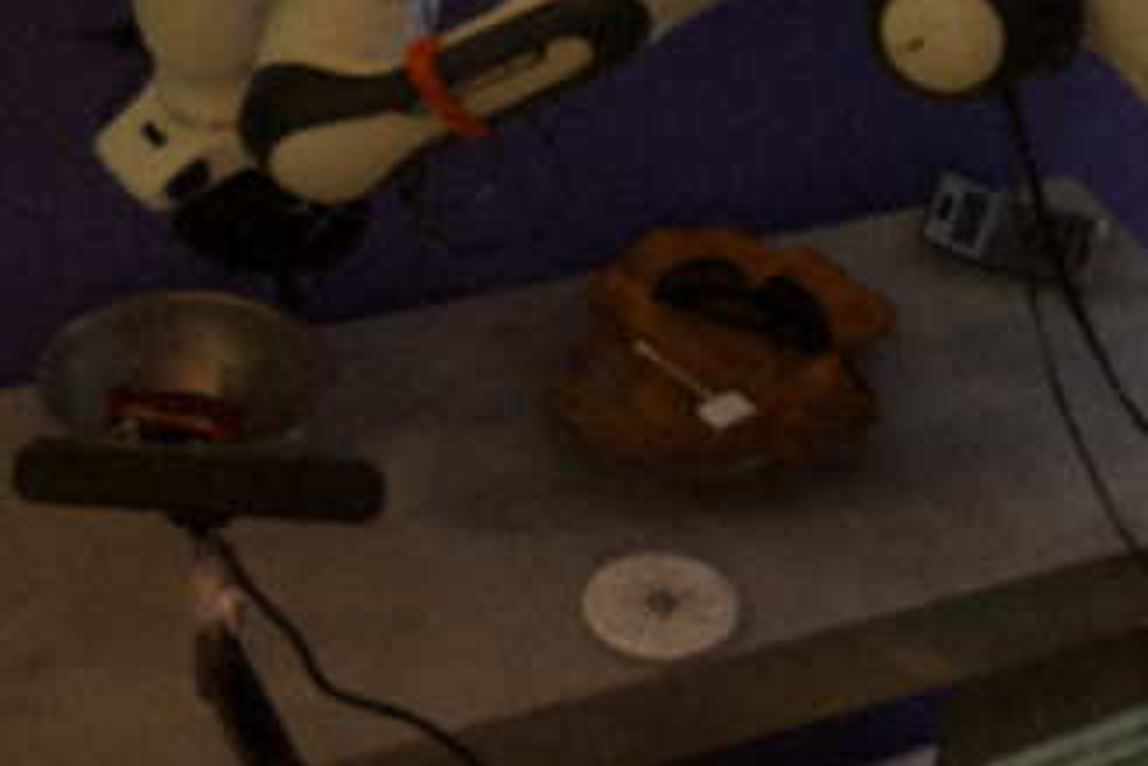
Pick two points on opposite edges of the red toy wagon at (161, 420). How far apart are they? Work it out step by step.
Real size ≈ 9.2 cm
Edge pixels: (112, 430), (244, 405)
Apparent size = sqrt((244 - 112)^2 + (430 - 405)^2) = 134 px
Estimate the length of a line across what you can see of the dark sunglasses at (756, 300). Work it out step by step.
Real size ≈ 12.5 cm
Edge pixels: (668, 271), (828, 324)
Apparent size = sqrt((828 - 668)^2 + (324 - 271)^2) = 169 px
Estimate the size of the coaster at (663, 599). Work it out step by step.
Real size ≈ 10.4 cm
Edge pixels: (585, 605), (738, 605)
Apparent size = 738 - 585 = 153 px
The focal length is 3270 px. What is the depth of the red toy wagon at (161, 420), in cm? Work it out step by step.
Depth = focal length * real size / apparent size = 3270 * 9.2 / 134 = 224.5 cm
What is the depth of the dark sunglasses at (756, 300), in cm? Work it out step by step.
Depth = focal length * real size / apparent size = 3270 * 12.5 / 169 = 241.9 cm
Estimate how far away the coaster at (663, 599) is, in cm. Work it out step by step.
Depth = focal length * real size / apparent size = 3270 * 10.4 / 153 = 222.3 cm
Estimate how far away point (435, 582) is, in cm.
222.1
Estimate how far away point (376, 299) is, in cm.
247.4
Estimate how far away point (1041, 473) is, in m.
2.40
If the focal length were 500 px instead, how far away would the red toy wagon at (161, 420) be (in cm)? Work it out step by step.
Depth = focal length * real size / apparent size = 500 * 9.2 / 134 = 34.3 cm
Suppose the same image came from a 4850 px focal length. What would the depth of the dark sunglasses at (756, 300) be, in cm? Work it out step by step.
Depth = focal length * real size / apparent size = 4850 * 12.5 / 169 = 358.7 cm
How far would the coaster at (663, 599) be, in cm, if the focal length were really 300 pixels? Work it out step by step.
Depth = focal length * real size / apparent size = 300 * 10.4 / 153 = 20.4 cm
